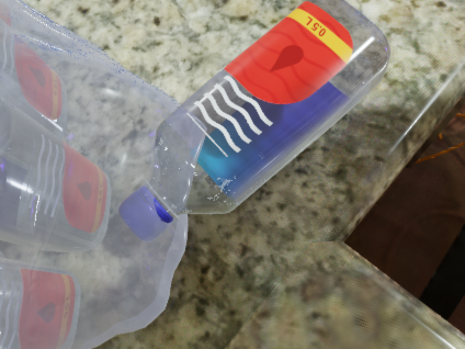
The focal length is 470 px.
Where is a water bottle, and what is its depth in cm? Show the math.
Location: (330, 35)
Opposite edges: (154, 199), (370, 19)
Apparent span = sqrt((370 - 154)^2 + (199 - 19)^2) = 281 px
Real span: about 15.7 cm
Depth = focal length * real span / apparent span = 470 * 15.7 / 281 = 26.3 cm
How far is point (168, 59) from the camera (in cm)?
35.3
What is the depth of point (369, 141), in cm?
30.4
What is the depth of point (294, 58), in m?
0.26
